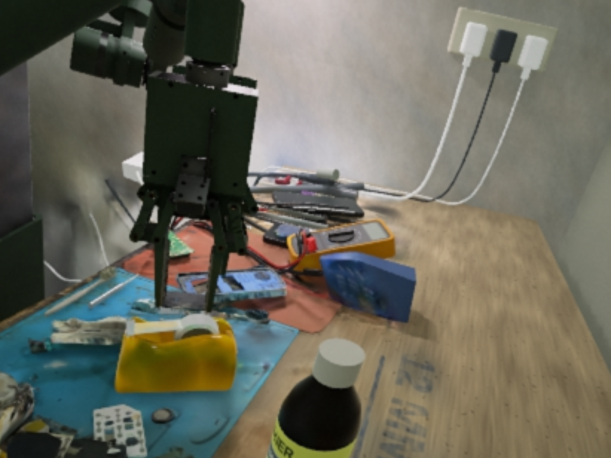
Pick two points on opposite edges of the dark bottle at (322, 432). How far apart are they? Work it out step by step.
Actual span ≈ 5.3 cm
Endpoints: (276, 419), (355, 442)
Apparent span = √((355 − 276)² + (442 − 419)²) = 82 px
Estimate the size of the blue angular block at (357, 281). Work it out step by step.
Actual span ≈ 12.2 cm
Endpoints: (322, 271), (413, 297)
Apparent span = √((413 − 322)² + (297 − 271)²) = 95 px
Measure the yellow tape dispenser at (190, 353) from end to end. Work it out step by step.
Actual span ≈ 9.9 cm
Endpoints: (120, 353), (236, 353)
Apparent span = 236 − 120 = 116 px
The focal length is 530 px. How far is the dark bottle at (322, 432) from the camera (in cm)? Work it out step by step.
Depth = focal length × actual span ÷ apparent span = 530 × 5.3 ÷ 82 = 34.3 cm
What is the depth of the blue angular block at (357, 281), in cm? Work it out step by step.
Depth = focal length × actual span ÷ apparent span = 530 × 12.2 ÷ 95 = 68.1 cm
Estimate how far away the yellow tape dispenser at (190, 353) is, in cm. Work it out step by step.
Depth = focal length × actual span ÷ apparent span = 530 × 9.9 ÷ 116 = 45.2 cm
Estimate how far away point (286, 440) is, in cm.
33.7
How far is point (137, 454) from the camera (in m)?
0.407
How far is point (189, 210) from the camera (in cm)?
46.4
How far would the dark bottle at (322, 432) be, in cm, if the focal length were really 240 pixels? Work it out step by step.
Depth = focal length × actual span ÷ apparent span = 240 × 5.3 ÷ 82 = 15.5 cm
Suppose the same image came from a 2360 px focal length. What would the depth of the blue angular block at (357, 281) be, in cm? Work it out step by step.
Depth = focal length × actual span ÷ apparent span = 2360 × 12.2 ÷ 95 = 303.1 cm
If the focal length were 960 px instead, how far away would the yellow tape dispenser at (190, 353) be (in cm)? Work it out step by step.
Depth = focal length × actual span ÷ apparent span = 960 × 9.9 ÷ 116 = 81.9 cm
